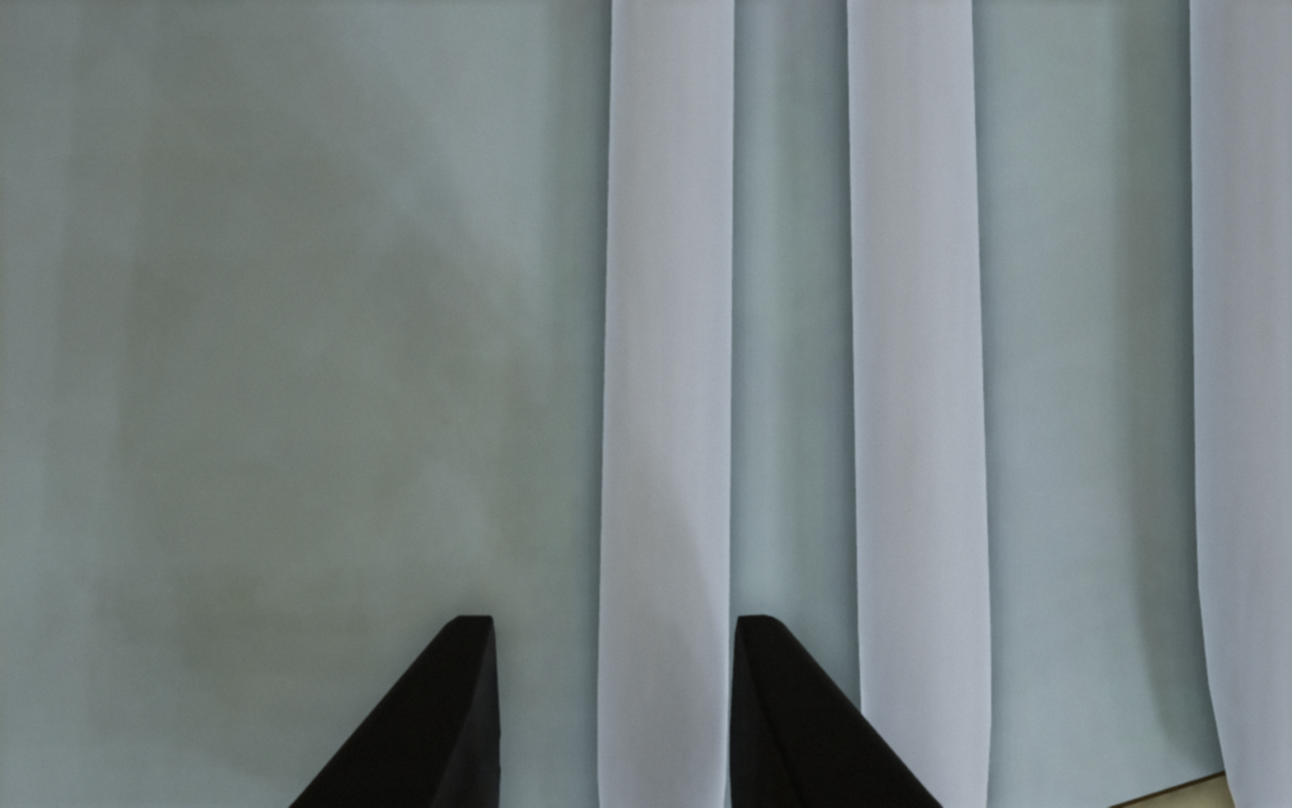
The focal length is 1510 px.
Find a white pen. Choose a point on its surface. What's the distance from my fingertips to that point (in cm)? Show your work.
Where the fingertips would meet: pixel (615, 680), depth ≈ 11.4 cm
White pen: pixel (655, 493), depth ≈ 11.9 cm
Ahead = object depth − fingertip depth = 11.9 − 11.4 = 0.5 cm
Right of the fingertips ≈ 0.3 cm
Down from the fingertips ≈ -1.4 cm
Distance = √(ahead² + right² + down²) = √(0.5² + 0.3² + (-1.4)²) = 1.5 cm
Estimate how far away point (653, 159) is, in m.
0.12
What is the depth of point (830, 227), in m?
0.13
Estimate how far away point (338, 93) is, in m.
0.14
